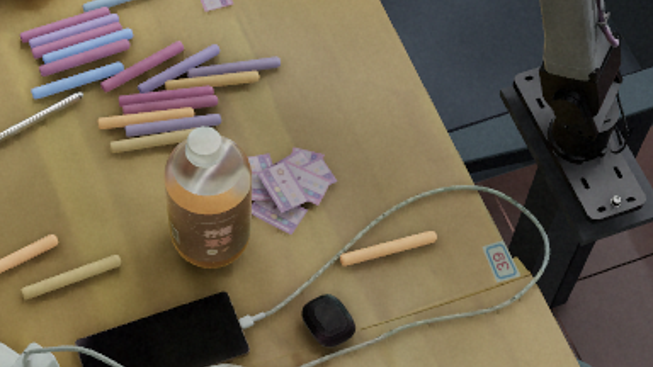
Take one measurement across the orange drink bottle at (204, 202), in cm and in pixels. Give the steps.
Actual size ≈ 8.5 cm
Edge pixels: (166, 206), (251, 199)
Apparent size = √((251 - 166)² + (206 - 199)²) = 85 px
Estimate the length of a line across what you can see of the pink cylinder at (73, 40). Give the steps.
Actual size ≈ 10.7 cm
Edge pixels: (32, 54), (120, 25)
Apparent size = √((120 - 32)² + (54 - 25)²) = 93 px
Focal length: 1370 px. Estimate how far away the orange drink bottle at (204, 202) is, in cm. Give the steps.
Distance from the camera = focal length · actual size / apparent size = 1370 · 8.5 / 85 = 137.0 cm
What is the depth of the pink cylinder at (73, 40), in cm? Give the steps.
Distance from the camera = focal length · actual size / apparent size = 1370 · 10.7 / 93 = 157.6 cm
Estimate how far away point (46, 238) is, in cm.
145.9
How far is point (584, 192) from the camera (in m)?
1.475
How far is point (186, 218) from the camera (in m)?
1.363
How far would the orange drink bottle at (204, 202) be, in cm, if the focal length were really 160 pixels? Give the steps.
Distance from the camera = focal length · actual size / apparent size = 160 · 8.5 / 85 = 16.0 cm
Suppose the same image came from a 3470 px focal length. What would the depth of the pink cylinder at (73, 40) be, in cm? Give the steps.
Distance from the camera = focal length · actual size / apparent size = 3470 · 10.7 / 93 = 399.2 cm
